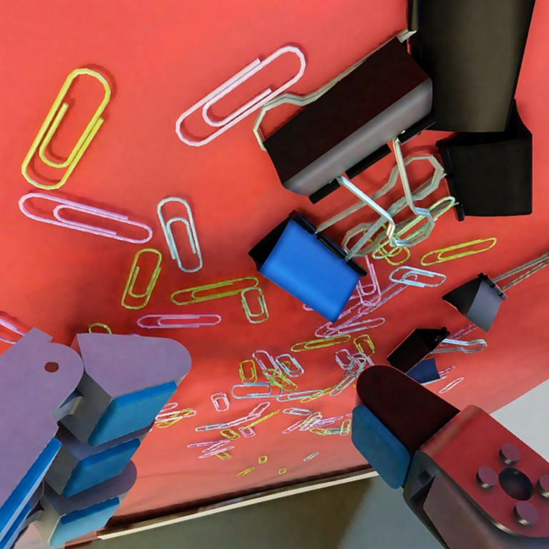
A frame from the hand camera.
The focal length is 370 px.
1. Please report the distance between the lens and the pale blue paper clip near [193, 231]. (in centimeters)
Approx. 9.2 centimeters
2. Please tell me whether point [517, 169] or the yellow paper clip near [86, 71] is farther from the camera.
Point [517, 169]
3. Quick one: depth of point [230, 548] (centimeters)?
Approx. 51.7 centimeters
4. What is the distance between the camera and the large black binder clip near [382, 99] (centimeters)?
Approx. 6.3 centimeters
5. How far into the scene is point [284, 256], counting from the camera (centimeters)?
Approx. 9.6 centimeters
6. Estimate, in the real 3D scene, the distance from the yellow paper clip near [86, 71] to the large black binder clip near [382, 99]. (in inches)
Approx. 1.9 inches
